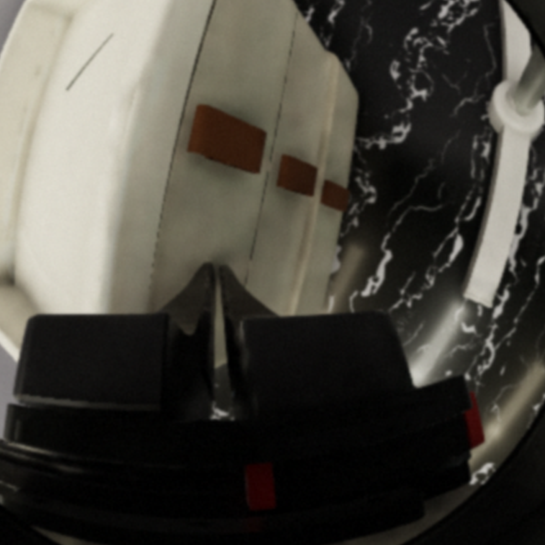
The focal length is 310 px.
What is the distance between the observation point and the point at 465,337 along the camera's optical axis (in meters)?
0.259

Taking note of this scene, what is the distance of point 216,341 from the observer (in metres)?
0.174

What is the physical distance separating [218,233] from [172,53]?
0.285 ft

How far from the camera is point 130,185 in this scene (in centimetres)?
9.6

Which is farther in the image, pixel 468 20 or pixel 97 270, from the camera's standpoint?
pixel 468 20

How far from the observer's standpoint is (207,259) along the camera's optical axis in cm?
14.7

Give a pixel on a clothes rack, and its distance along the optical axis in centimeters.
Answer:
[508,180], 21.2 centimeters

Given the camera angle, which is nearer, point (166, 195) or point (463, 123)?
point (166, 195)

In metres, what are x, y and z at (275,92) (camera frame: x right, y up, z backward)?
(0.004, 0.106, -0.161)

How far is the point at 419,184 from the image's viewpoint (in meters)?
0.271

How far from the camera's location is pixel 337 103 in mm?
238

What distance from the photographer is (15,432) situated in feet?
0.075

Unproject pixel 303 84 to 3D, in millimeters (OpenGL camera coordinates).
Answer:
(26, 133, -190)

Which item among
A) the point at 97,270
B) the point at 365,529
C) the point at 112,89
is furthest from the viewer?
the point at 112,89

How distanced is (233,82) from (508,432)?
39.6cm

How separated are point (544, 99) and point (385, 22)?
0.655 feet

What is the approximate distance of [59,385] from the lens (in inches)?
1.05

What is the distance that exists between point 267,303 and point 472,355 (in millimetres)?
216
